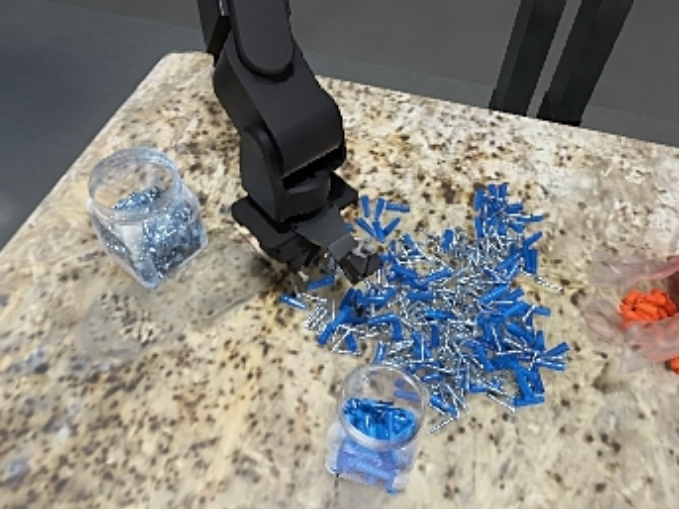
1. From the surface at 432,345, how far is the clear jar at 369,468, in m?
around 0.151 m
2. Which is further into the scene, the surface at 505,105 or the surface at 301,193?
the surface at 505,105
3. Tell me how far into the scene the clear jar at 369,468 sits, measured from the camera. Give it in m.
around 0.459 m
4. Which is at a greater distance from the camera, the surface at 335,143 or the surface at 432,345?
the surface at 432,345
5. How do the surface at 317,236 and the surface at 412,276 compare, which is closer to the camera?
the surface at 317,236
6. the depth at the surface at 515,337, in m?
around 0.572 m
